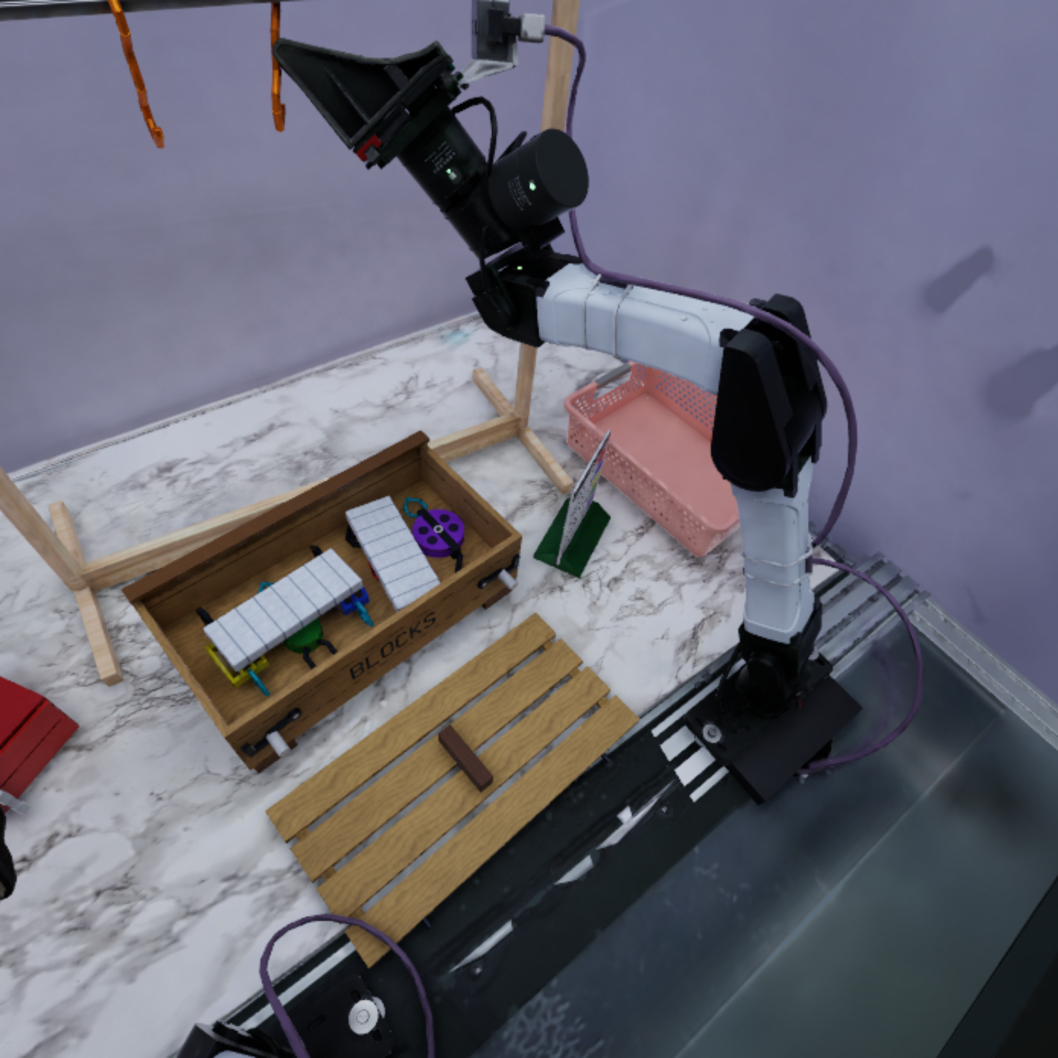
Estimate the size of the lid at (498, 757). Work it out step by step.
Physical span ≈ 35.7 cm
Edge pixels: (318, 891), (602, 682)
Span in pixels = √((602 - 318)² + (891 - 682)²) = 353 px
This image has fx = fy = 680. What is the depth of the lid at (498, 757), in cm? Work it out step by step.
Depth = focal length · physical span / span in pixels = 680 · 35.7 / 353 = 68.8 cm
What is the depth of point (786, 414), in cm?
51.7
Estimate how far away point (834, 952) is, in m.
0.68
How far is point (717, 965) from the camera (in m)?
0.66
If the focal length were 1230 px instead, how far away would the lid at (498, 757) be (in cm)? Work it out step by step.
Depth = focal length · physical span / span in pixels = 1230 · 35.7 / 353 = 124.4 cm
